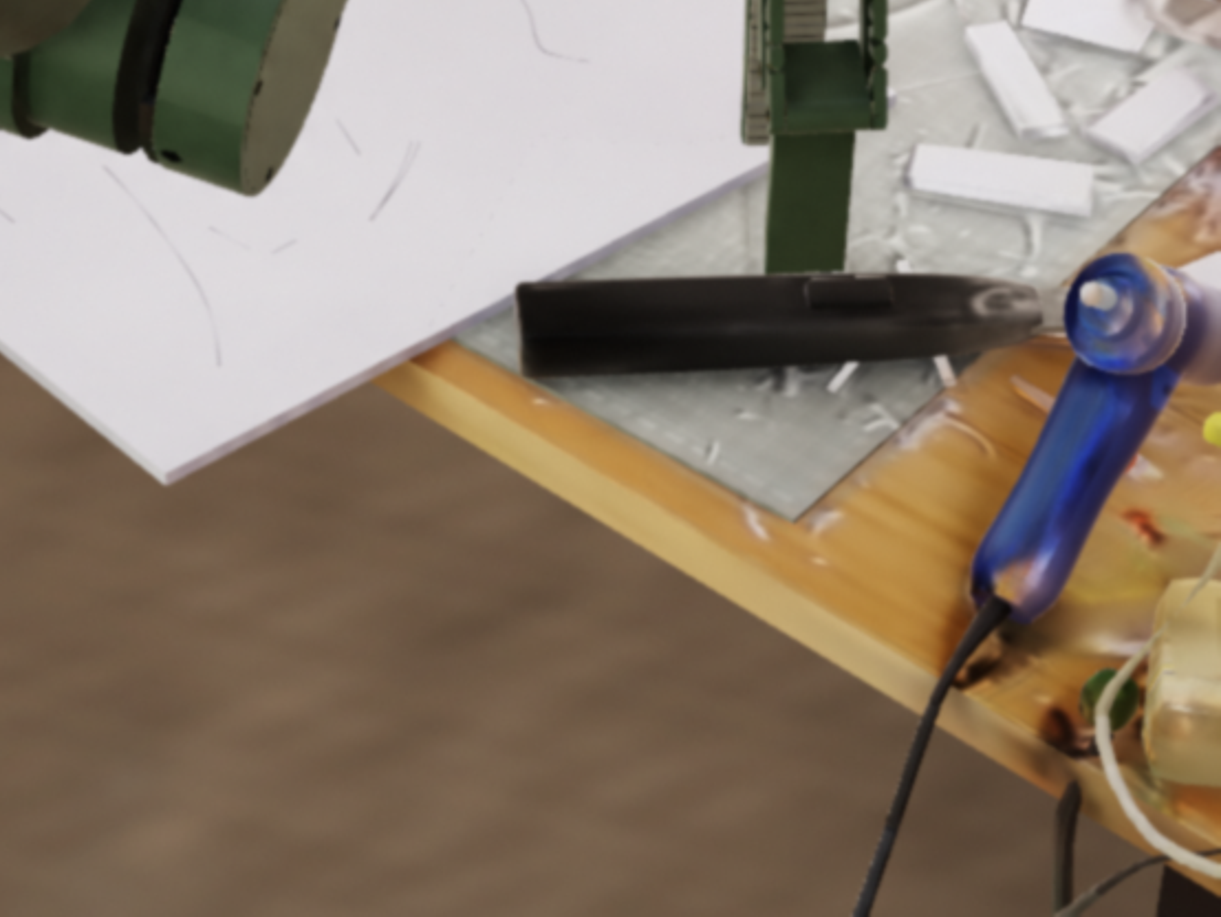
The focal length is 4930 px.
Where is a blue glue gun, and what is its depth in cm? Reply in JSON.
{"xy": [1043, 536], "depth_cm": 139.8}
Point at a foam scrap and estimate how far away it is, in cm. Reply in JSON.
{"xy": [986, 173], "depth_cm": 155.5}
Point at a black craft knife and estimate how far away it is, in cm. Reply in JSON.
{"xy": [569, 311], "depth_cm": 148.3}
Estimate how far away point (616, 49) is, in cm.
159.9
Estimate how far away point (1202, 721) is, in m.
1.348
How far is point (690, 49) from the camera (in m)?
1.600
